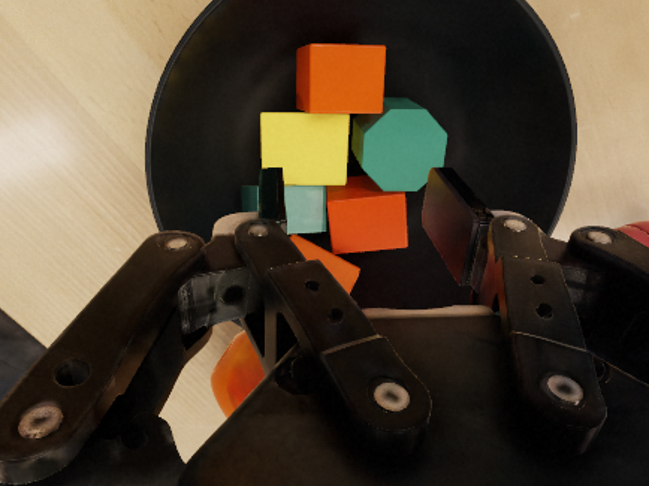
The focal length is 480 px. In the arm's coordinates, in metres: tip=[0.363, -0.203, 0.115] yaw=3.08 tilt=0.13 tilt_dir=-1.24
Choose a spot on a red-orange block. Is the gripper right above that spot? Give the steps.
Red-orange block: pixel (335, 65)
Going straight down, the gripper lands at: (335, 151)
Error right in the image ≈ -0.002 m
Error up in the image ≈ 0.037 m
Image right, in the arm's axes = (cos(yaw), sin(yaw)) = (cos(3.08), sin(3.08)) = (-0.998, 0.062)
Image up, in the arm's axes = (-sin(yaw), cos(yaw)) = (-0.062, -0.998)
Move = error right × image right + error up × image up = -0.002 × (-0.998, 0.062) + 0.037 × (-0.062, -0.998) = (0.000, -0.037) m
New position = tip + move = (0.363, -0.203) + (0.000, -0.037) = (0.363, -0.240) m
Distance to move = √(0.000² + (-0.037)²) = 0.037 m
Lined up (within 0.02 m)? 0.037 ≥ 0.02, so no
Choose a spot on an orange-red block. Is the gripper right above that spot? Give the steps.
Orange-red block: pixel (358, 207)
Going straight down, the gripper lands at: (335, 151)
Error right in the image ≈ 0.012 m
Error up in the image ≈ -0.024 m
Image right, in the arm's axes = (cos(yaw), sin(yaw)) = (cos(3.08), sin(3.08)) = (-0.998, 0.062)
Image up, in the arm's axes = (-sin(yaw), cos(yaw)) = (-0.062, -0.998)
Move = error right × image right + error up × image up = 0.012 × (-0.998, 0.062) + (-0.024) × (-0.062, -0.998) = (-0.010, 0.025) m
New position = tip + move = (0.363, -0.203) + (-0.010, 0.025) = (0.353, -0.178) m
Distance to move = √((-0.010)² + 0.025²) = 0.027 m
Lined up (within 0.02 m)? 0.027 ≥ 0.02, so no
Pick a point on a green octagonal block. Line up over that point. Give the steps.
Green octagonal block: pixel (410, 156)
Going straight down, the gripper lands at: (335, 151)
Error right in the image ≈ 0.033 m
Error up in the image ≈ 0.000 m
Image right, in the arm's axes = (cos(yaw), sin(yaw)) = (cos(3.08), sin(3.08)) = (-0.998, 0.062)
Image up, in the arm's axes = (-sin(yaw), cos(yaw)) = (-0.062, -0.998)
Move = error right × image right + error up × image up = 0.033 × (-0.998, 0.062) + 0.000 × (-0.062, -0.998) = (-0.033, 0.002) m
New position = tip + move = (0.363, -0.203) + (-0.033, 0.002) = (0.330, -0.201) m
Distance to move = √((-0.033)² + 0.002²) = 0.033 m
Lined up before the move (within 0.02 m)? 0.033 ≥ 0.02, so no
